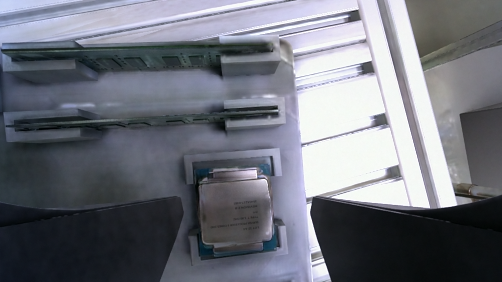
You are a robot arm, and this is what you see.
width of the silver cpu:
44 millimetres
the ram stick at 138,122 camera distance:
126 millimetres
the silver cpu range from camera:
134 millimetres
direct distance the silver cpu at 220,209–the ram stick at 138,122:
66 millimetres
